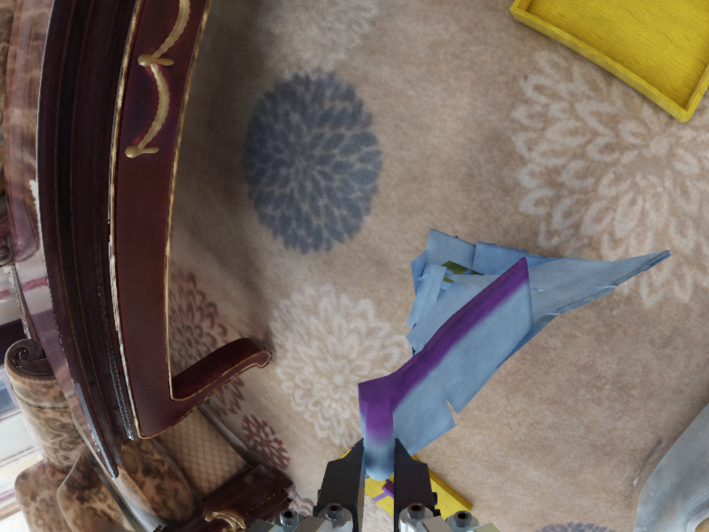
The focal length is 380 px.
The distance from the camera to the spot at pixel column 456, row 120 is 54.1 centimetres.
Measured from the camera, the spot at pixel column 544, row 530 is 63.1 centimetres away.
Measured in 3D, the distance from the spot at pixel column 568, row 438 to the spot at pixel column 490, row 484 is 21.9 centimetres.
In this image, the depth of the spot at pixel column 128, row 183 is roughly 41.6 centimetres.
